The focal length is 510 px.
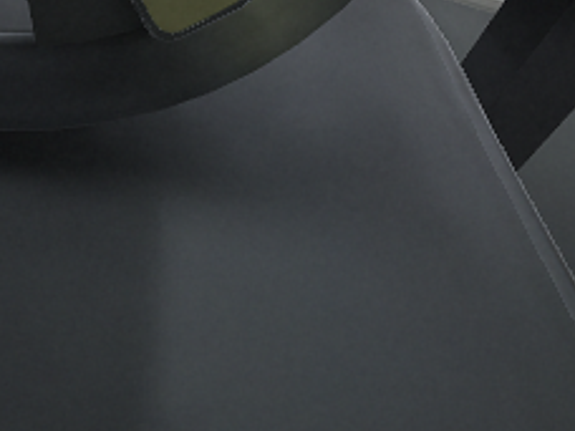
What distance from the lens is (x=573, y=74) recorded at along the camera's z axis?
2.153 ft

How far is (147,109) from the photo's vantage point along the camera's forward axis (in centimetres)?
10.9

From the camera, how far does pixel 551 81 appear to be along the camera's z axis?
2.174 feet

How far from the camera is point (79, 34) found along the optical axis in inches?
3.92

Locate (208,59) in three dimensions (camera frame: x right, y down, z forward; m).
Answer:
(-0.017, -0.034, 0.103)

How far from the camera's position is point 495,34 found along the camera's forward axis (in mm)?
696

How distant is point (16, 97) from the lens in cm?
10.1

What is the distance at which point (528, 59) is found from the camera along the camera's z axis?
0.633 m

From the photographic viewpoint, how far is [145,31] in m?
0.100

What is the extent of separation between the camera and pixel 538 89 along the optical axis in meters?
0.670
